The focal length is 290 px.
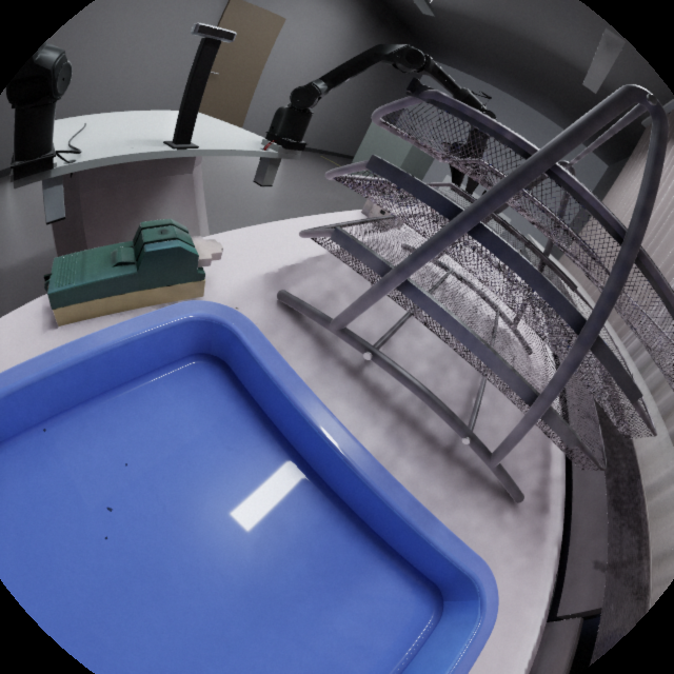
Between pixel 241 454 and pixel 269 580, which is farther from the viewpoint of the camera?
pixel 241 454

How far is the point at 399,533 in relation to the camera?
119 mm

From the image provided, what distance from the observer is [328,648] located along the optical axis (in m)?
0.078

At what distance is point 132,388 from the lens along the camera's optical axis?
0.131 metres

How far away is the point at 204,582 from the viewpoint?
8.4 centimetres

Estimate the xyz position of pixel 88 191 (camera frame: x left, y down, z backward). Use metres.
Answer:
(0.699, -0.411, -0.514)

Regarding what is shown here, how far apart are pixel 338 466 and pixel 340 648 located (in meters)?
0.101

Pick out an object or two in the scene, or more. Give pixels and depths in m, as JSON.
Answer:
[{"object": "grey mesh rack", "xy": [590, 338], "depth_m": 0.113}]

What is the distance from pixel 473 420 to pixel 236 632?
0.207 m

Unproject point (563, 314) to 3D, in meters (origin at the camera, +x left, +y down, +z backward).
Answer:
(-0.128, -0.013, -0.126)

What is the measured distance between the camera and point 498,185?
0.114m

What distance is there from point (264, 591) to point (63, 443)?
124 millimetres

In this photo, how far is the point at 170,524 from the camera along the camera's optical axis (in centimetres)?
9.6

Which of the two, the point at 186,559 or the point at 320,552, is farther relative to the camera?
the point at 320,552

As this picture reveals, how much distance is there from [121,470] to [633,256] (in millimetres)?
275

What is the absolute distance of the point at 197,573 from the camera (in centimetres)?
8.6

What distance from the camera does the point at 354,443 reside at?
0.135 m

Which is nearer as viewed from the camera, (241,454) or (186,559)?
(186,559)
